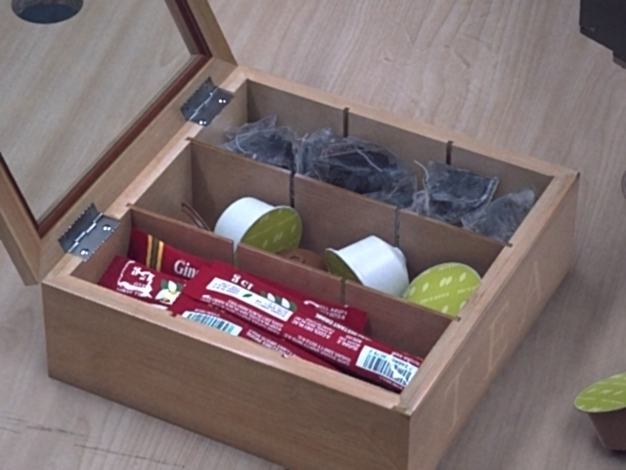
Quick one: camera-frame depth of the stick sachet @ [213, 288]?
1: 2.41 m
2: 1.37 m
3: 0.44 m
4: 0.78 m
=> 2
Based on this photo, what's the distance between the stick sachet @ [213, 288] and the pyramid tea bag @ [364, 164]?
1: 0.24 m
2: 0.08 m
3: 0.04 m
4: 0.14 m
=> 4
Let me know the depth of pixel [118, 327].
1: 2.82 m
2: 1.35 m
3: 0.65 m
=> 2
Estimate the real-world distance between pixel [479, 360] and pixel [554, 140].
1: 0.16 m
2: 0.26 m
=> 2
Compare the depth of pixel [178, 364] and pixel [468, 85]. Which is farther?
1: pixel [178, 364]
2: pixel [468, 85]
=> 2
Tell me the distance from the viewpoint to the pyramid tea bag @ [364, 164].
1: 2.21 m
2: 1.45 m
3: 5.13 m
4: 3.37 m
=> 2
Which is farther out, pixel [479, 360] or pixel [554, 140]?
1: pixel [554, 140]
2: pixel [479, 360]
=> 1
